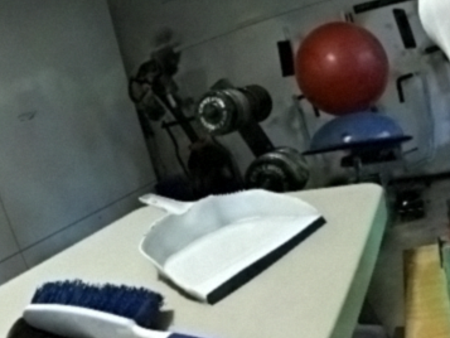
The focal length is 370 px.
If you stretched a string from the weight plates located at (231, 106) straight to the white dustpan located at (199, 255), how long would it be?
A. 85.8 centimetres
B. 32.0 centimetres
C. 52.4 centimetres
C
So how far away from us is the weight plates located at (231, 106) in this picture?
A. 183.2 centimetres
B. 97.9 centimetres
B
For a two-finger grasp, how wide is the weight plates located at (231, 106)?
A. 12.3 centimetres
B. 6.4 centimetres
A
